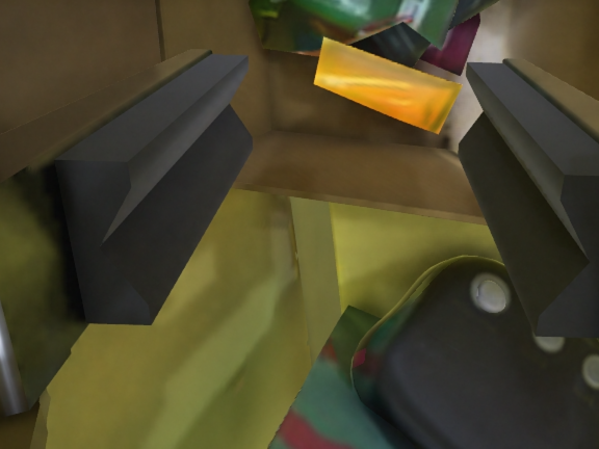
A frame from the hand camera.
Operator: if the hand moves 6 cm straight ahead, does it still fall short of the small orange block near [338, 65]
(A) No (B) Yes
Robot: A
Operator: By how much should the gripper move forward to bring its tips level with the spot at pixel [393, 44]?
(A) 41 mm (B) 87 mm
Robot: A
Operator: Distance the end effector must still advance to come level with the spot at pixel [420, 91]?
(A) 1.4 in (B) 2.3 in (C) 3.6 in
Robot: A
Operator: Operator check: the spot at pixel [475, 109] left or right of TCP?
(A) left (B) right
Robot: B
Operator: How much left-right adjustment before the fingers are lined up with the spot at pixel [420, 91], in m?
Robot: right: 0.017 m
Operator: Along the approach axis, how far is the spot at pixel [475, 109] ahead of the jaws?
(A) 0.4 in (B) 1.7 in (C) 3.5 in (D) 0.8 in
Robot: B
